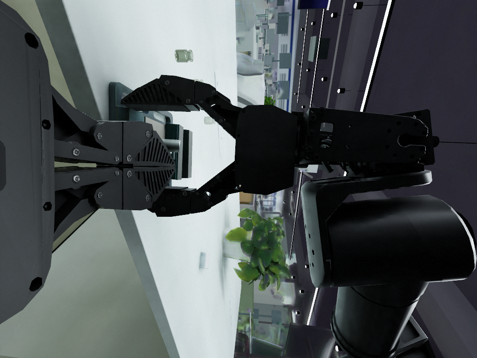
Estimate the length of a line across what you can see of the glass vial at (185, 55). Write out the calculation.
Actual span ≈ 3.4 cm
Edges: (174, 55), (193, 55)
Span in pixels = 193 - 174 = 19 px
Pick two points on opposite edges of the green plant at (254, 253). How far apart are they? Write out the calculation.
Actual span ≈ 35.5 cm
Edges: (249, 208), (259, 290)
Span in pixels = √((259 - 249)² + (290 - 208)²) = 83 px
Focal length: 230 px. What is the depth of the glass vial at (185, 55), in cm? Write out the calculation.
Depth = focal length · actual span / span in pixels = 230 · 3.4 / 19 = 41.2 cm
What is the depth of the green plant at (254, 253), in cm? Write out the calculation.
Depth = focal length · actual span / span in pixels = 230 · 35.5 / 83 = 98.4 cm
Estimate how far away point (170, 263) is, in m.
0.426
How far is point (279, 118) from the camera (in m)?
0.201
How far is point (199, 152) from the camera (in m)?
0.589
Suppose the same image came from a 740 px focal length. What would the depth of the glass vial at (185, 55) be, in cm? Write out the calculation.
Depth = focal length · actual span / span in pixels = 740 · 3.4 / 19 = 132.4 cm
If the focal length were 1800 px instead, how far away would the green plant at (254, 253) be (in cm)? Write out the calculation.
Depth = focal length · actual span / span in pixels = 1800 · 35.5 / 83 = 769.9 cm
